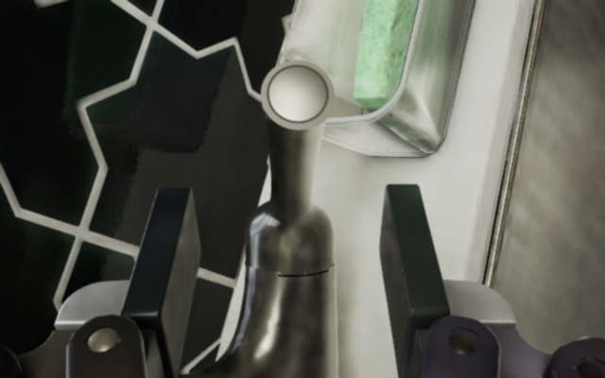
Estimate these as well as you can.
the spot at pixel (233, 357) sideways correction: 23 millimetres to the left
the spot at pixel (206, 328) lateral side vs the fingertips: Left
left/right shift for the spot at pixel (573, 31): 157 millimetres to the right
approach-axis distance from the jaw tips to the spot at pixel (206, 328): 109 millimetres
TCP to the spot at pixel (573, 31) along tool axis: 222 millimetres
